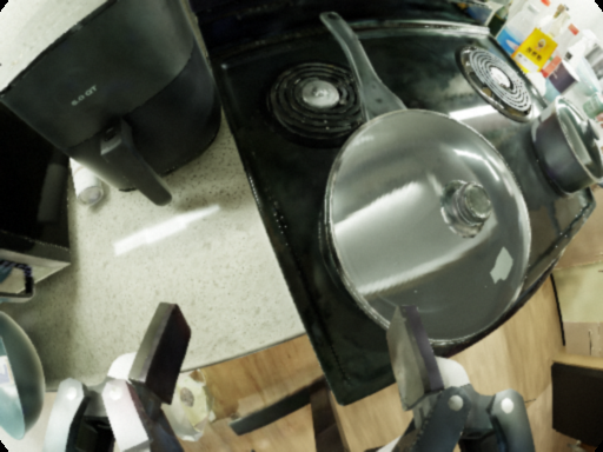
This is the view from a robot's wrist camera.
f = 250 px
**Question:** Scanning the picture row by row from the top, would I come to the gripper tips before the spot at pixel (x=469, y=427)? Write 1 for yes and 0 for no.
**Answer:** 1.

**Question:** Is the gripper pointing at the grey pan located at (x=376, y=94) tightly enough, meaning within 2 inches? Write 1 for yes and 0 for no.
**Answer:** 0

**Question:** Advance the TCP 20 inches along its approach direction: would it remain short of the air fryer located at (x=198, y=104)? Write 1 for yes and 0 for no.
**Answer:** 0

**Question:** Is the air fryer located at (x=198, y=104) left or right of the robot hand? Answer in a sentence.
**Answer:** From the hand's current position, the air fryer located at (x=198, y=104) is to the left.

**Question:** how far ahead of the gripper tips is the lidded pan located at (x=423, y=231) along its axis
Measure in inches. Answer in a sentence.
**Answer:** For the fingertips to be even with the lidded pan located at (x=423, y=231), the arm must advance 4.0 inches.

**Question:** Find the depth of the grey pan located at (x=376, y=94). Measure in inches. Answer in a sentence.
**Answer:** The depth at the grey pan located at (x=376, y=94) is 10.6 inches.

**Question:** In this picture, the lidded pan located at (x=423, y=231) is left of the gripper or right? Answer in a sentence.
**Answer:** Relative to my fingers, the lidded pan located at (x=423, y=231) is on my right.

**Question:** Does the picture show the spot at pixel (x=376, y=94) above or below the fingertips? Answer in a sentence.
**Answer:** In the picture, the spot at pixel (x=376, y=94) is above the fingertips.

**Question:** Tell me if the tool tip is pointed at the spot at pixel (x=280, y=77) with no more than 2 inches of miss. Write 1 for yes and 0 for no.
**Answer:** 0

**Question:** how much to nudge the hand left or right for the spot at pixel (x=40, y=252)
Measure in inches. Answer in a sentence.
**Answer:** To be in line with the spot at pixel (x=40, y=252), the fingertips should slide 15.9 inches left.

